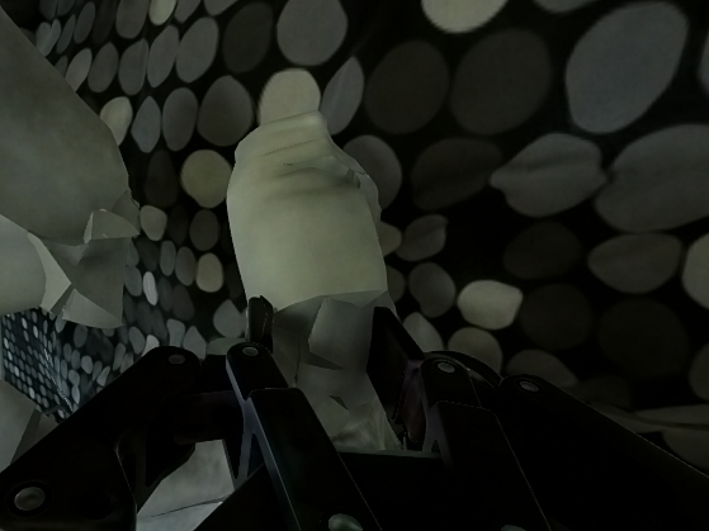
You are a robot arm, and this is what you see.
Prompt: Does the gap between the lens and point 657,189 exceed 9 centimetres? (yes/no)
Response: yes

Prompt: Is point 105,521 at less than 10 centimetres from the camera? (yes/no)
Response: yes

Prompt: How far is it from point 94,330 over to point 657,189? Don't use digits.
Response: fifty centimetres

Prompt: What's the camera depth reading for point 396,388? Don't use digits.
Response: fifteen centimetres

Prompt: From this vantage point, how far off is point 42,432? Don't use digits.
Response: ten centimetres

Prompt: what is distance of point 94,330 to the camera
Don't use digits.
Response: forty-nine centimetres

